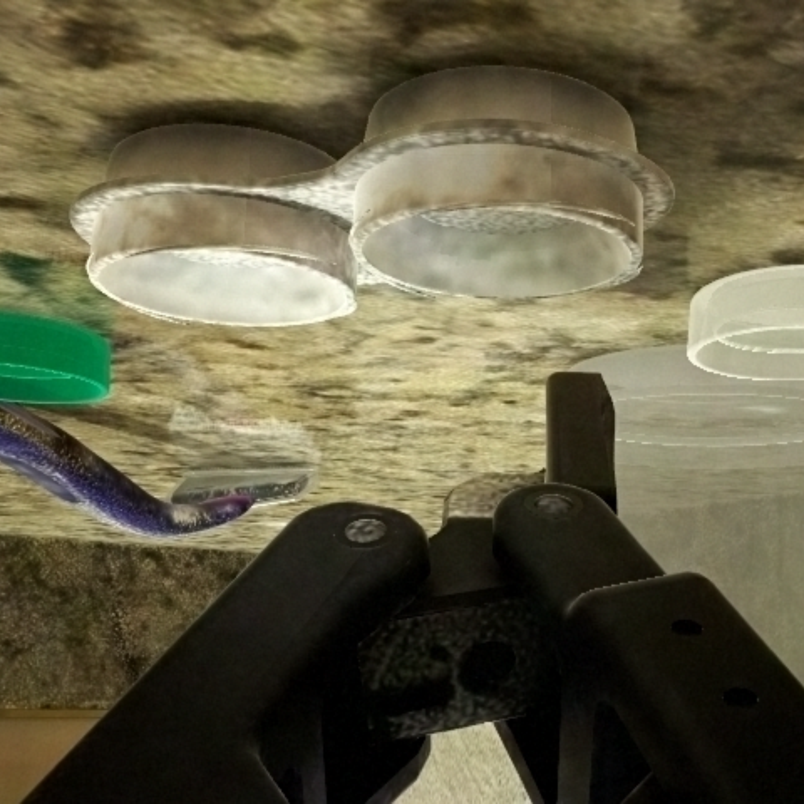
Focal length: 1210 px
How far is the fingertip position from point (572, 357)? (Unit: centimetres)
4.8 cm from the fingertips.

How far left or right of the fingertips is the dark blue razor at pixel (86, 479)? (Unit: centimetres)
That's 13.1 cm to the left.

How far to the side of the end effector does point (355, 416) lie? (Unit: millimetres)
About 73 mm to the left, I think.

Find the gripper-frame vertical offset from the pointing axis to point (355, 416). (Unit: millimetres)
You'd move 36 mm down.

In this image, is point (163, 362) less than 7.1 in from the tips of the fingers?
yep

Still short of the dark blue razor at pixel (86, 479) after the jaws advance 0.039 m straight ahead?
yep

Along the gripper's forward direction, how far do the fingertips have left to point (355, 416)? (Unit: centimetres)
That'd be 8.6 cm.

